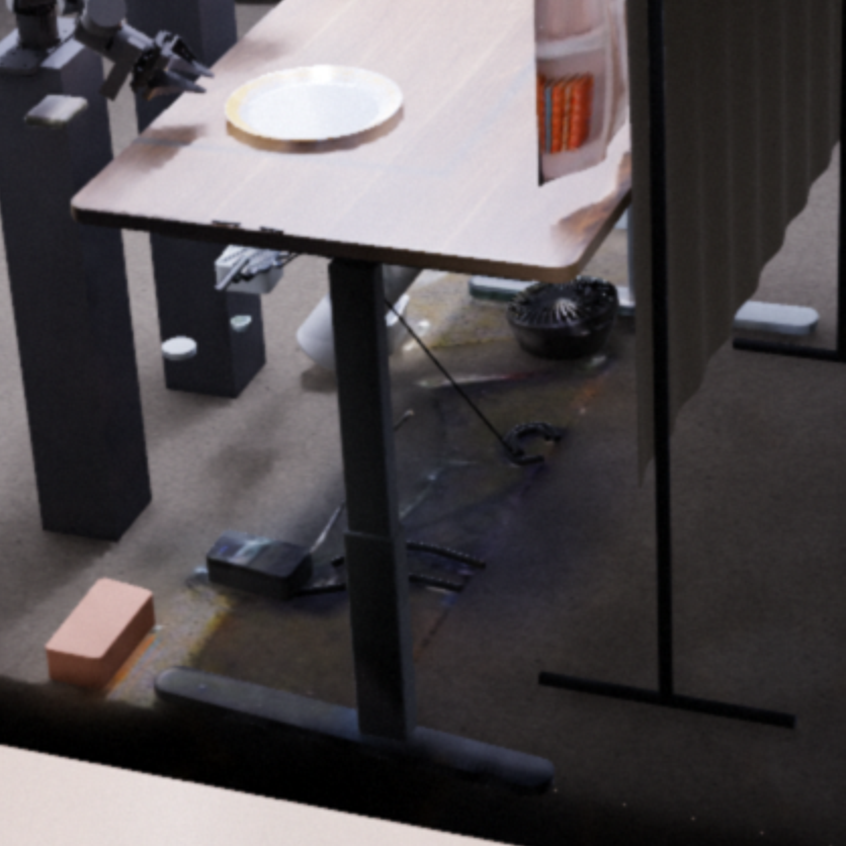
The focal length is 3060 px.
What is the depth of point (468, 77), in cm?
455.5
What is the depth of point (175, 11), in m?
5.165
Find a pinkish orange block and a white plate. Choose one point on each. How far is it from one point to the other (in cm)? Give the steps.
Pinkish orange block: pixel (102, 622), depth ≈ 481.2 cm
White plate: pixel (328, 110), depth ≈ 448.3 cm
Offset across the image ≈ 85.3 cm
Depth offset = 481.2 - 448.3 = 32.9 cm
Straight-line distance = √(offset across the image² + depth offset²) = √(85.3² + 32.9²) = 91.4 cm
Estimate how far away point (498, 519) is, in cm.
511.1
